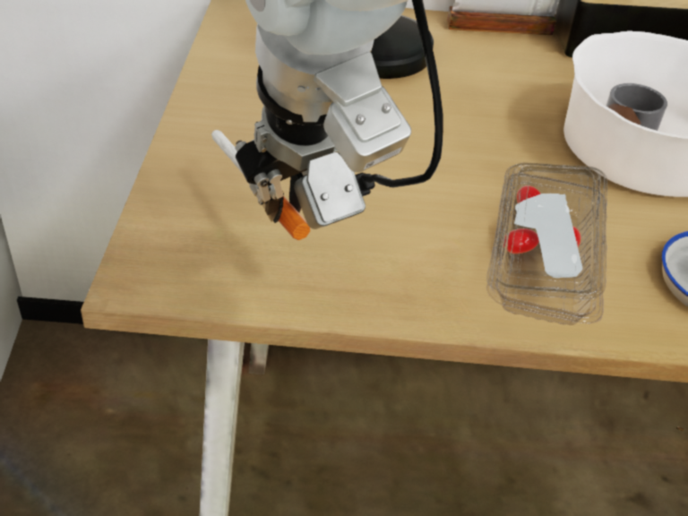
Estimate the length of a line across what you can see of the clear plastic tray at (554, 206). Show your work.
True size ≈ 10.3 cm
Opposite edges: (494, 240), (607, 247)
Size in the image = sqrt((607 - 494)^2 + (247 - 240)^2) = 113 px
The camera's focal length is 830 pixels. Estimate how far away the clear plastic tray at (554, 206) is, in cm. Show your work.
Distance = focal length * true size / size in the image = 830 * 10.3 / 113 = 75.7 cm
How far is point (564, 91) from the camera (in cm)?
107.3
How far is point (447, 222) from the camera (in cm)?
85.5
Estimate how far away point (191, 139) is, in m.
0.933
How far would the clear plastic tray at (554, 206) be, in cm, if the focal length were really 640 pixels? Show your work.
Distance = focal length * true size / size in the image = 640 * 10.3 / 113 = 58.3 cm
